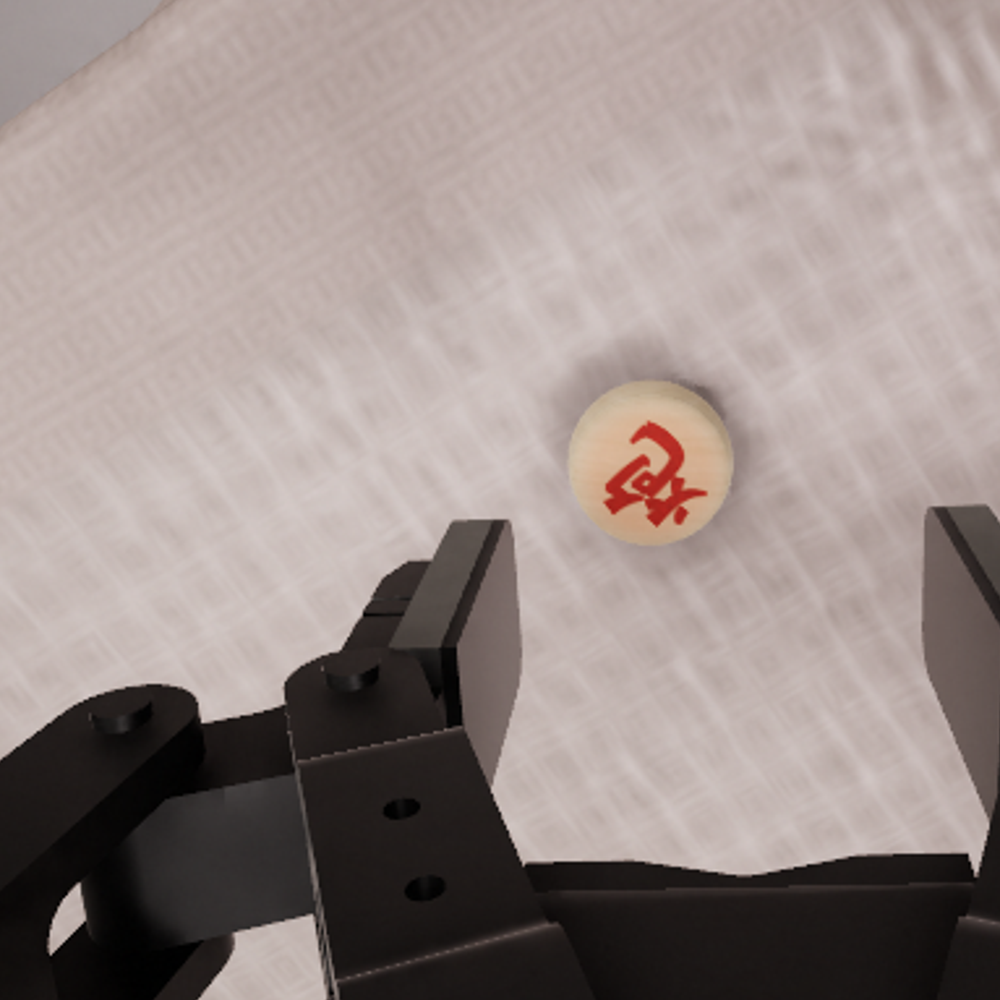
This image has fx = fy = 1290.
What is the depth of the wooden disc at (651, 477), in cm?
18.9
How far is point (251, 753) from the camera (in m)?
0.112
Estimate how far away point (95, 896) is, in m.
0.108
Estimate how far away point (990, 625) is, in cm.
12.5
